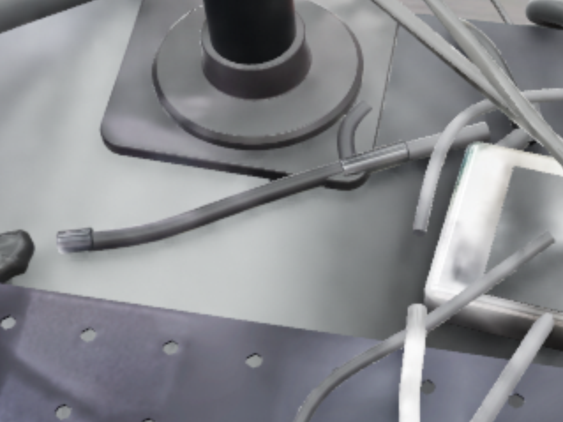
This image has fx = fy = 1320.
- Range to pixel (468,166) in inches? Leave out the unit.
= 16.1
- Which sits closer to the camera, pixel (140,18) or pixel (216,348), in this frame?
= pixel (216,348)
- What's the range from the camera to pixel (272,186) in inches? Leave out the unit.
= 16.8
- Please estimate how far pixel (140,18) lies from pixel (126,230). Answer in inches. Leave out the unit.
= 3.5
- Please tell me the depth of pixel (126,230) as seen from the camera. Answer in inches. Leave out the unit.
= 16.6
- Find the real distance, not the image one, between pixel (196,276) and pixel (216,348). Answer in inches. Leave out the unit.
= 1.4
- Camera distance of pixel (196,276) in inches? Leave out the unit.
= 16.4
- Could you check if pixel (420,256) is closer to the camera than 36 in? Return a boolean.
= True
